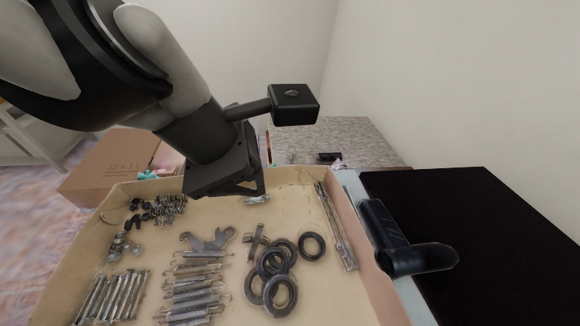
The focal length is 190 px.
**At what distance from the camera does point <188, 259> appear? In centimetres, please.**
26.4 centimetres

**how far point <188, 259> from the cross-shaped spring clip at pixel <263, 241>
In centimetres, please.**
10.5 centimetres

**The black angular fixture at pixel <414, 262> nearer to the lens than the coil springs at pixel <165, 210>?**
Yep

**Find the distance between the cross-shaped spring clip at pixel <263, 241> and the camera. In centimetres, please.**
28.8 centimetres

**How much deeper does the cardboard parts tray at pixel <374, 295> sit in the image than point <163, 84>? In centimetres, please.**
13.8 centimetres

**Estimate the camera's range to point <363, 152>. In centimetres, please.**
78.0 centimetres

**please estimate depth for point <551, 205>
In centimetres, please.**
39.6 centimetres

**is the camera less than 50 centimetres away from point <427, 267>**
Yep

